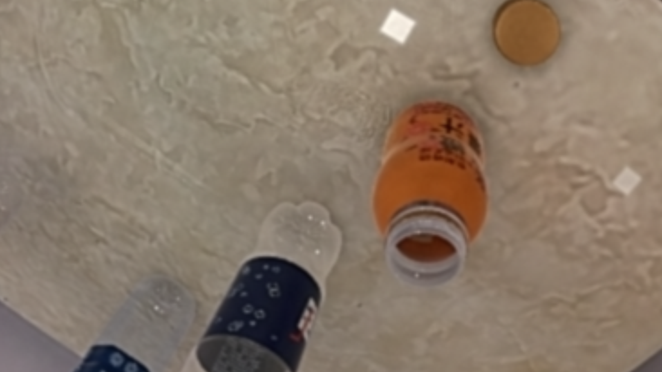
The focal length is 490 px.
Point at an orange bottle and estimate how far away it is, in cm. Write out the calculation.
Location: (424, 147)
Opposite edges: (372, 195), (487, 195)
Span in the image = 487 - 372 = 115 px
Physical span: about 5.8 cm
Distance = focal length * physical span / span in the image = 490 * 5.8 / 115 = 24.7 cm
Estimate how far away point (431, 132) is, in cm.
25.5
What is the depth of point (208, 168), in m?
0.373
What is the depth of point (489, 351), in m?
0.396
